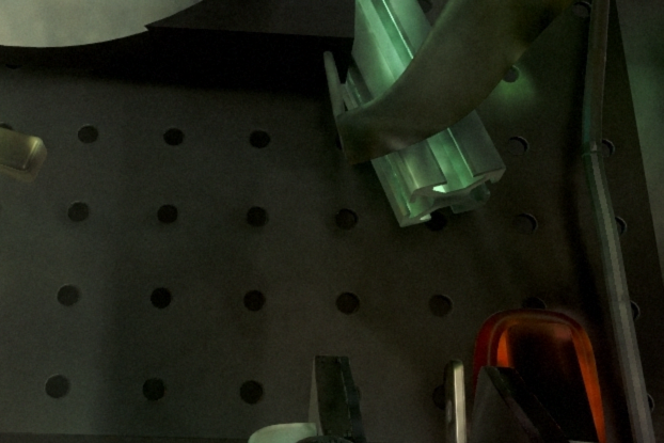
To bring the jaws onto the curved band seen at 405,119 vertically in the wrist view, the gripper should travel 5.4 cm up.
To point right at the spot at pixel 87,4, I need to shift 7.3 cm to the left and 8.0 cm up.
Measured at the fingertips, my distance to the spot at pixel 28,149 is 13.0 cm.
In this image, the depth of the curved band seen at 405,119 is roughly 19.8 cm.
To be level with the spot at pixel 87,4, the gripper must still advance 5.2 cm.
